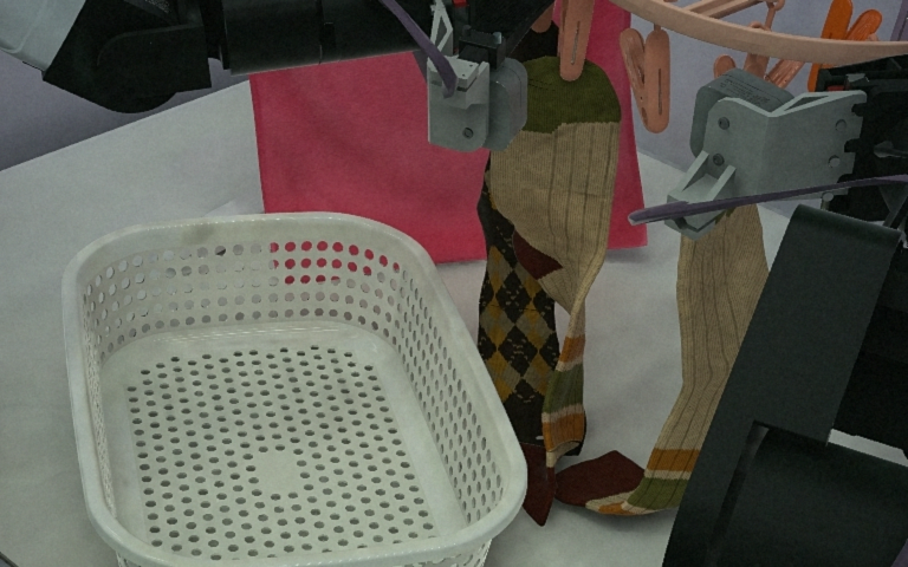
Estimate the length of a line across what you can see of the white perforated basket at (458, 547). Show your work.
Physical span ≈ 24.8 cm
Edge pixels: (70, 389), (495, 389)
Span in pixels = 495 − 70 = 425 px
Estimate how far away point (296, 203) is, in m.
1.240
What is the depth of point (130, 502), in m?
1.008
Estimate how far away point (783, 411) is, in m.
0.427
